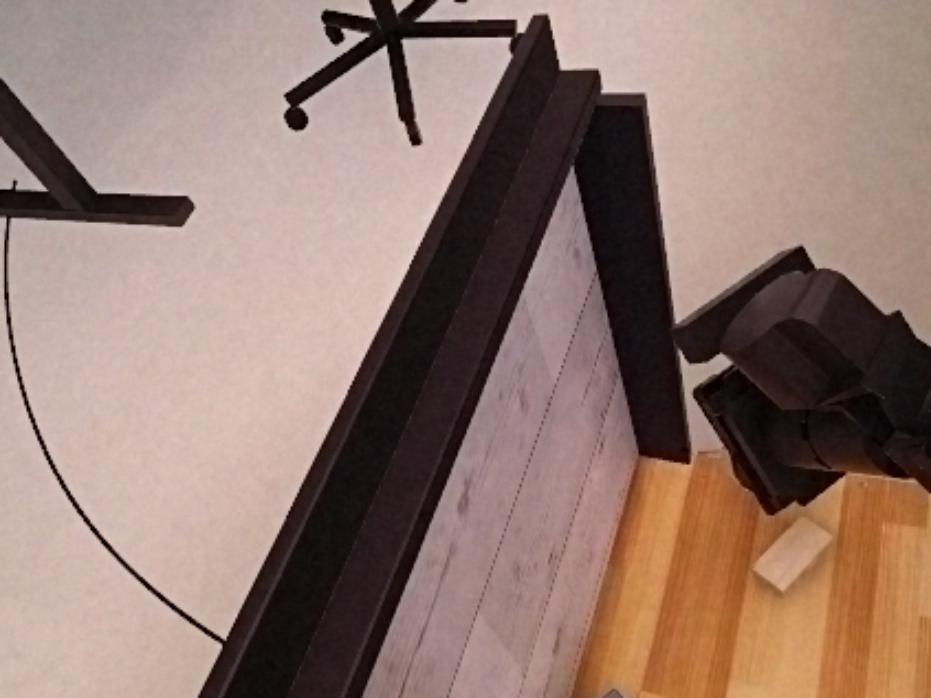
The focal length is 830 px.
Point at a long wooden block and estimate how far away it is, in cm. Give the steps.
Location: (795, 558)
Edge pixels: (764, 585), (820, 526)
Size in the image = sqrt((820 - 764)^2 + (585 - 526)^2) = 81 px
Actual size: about 6.2 cm
Distance from the camera = focal length * actual size / size in the image = 830 * 6.2 / 81 = 63.5 cm
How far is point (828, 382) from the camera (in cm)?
41.4
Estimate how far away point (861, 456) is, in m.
0.429
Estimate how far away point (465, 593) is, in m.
0.403
